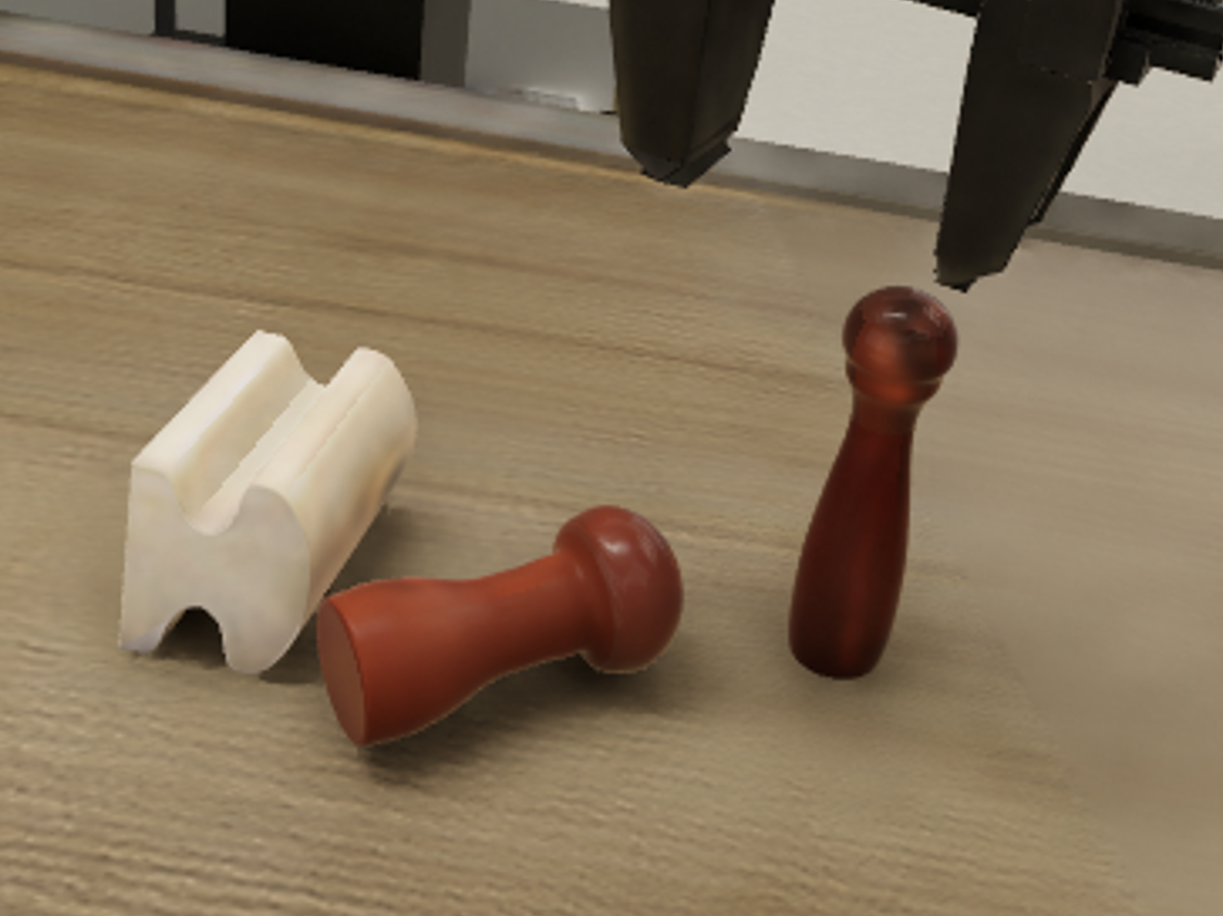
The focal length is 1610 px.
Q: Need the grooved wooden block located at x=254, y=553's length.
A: Approx. 5.5 centimeters.
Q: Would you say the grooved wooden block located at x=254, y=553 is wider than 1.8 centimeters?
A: Yes.
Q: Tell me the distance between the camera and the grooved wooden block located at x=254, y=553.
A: Approx. 25.2 centimeters.
